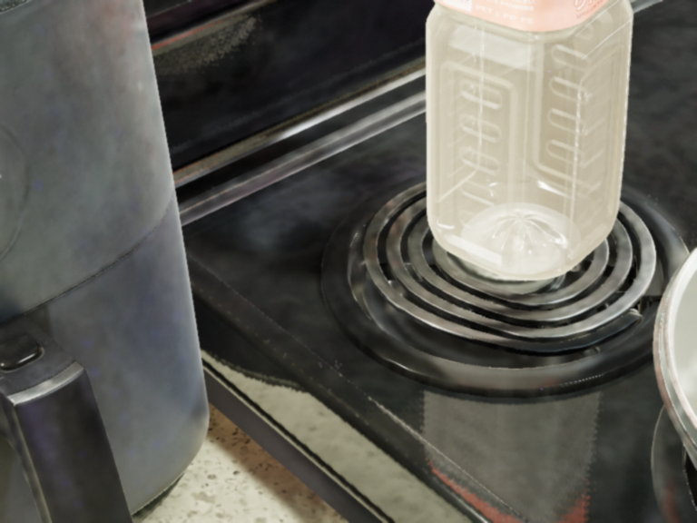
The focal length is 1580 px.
The depth of pixel [181, 420] is 736 mm.
Ranking the large clear bottle at [502, 195] and pixel [58, 259] by depth, the farther comes out as the large clear bottle at [502, 195].
The 3D distance between the large clear bottle at [502, 195] and pixel [256, 4] comes to 193 mm.
Along the camera's viewing axis, pixel [563, 18] is 682 mm out.
From the viewpoint, pixel [256, 4] is farther than pixel [51, 165] by approximately 244 mm.
A string stretched from pixel [653, 37] to pixel [563, 18] would measure 338 mm.
From the viewpoint of this photo, pixel [262, 113] is 891 mm away.
The distance between the lens and pixel [653, 37] is 1002 mm.
